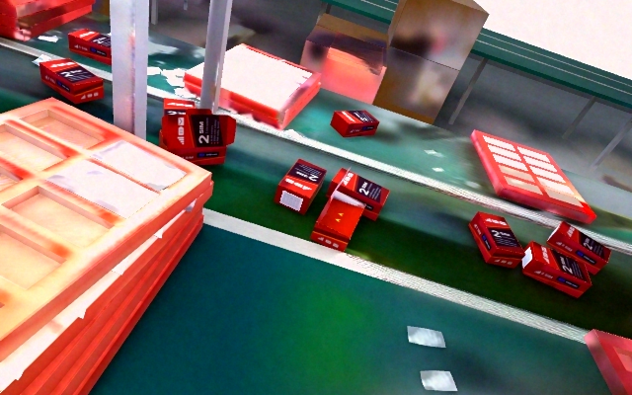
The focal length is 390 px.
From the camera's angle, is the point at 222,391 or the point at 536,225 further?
the point at 536,225

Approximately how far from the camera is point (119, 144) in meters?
0.643

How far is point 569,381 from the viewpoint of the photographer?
74.6 cm

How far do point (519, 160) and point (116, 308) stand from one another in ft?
4.649

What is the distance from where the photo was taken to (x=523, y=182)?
1.314 metres

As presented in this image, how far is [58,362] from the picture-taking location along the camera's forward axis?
0.431 metres

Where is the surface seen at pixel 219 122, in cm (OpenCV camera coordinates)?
(-22.9, -17.7, 92.6)

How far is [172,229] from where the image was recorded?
1.969ft

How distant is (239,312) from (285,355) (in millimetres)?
106

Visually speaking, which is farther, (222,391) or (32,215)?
(222,391)

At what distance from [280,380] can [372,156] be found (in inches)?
31.12

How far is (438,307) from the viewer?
31.53 inches

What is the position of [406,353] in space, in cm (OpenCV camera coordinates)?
(16.1, 27.7, 69.3)

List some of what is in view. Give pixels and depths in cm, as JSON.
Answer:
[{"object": "shut red box", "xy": [349, 120], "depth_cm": 125.6}, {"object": "red tray", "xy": [44, 274], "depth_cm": 44.9}]

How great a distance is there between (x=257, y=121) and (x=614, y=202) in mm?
1371

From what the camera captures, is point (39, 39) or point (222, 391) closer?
point (222, 391)

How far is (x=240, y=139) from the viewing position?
1.103m

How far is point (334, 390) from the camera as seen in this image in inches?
23.71
